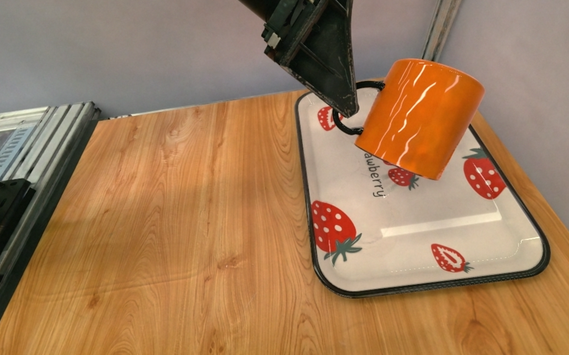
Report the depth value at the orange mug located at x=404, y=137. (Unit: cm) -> 19.9 cm or so.
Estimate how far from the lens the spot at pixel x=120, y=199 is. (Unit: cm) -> Somewhere near 41.0 cm.
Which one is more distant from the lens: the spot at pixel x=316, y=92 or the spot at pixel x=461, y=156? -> The spot at pixel x=461, y=156 is further away.
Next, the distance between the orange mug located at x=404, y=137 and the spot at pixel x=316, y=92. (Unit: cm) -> Best guess: 8.4 cm.
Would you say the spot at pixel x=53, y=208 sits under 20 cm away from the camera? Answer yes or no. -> no
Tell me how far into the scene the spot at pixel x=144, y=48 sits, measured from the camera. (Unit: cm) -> It's 48.7 cm away.
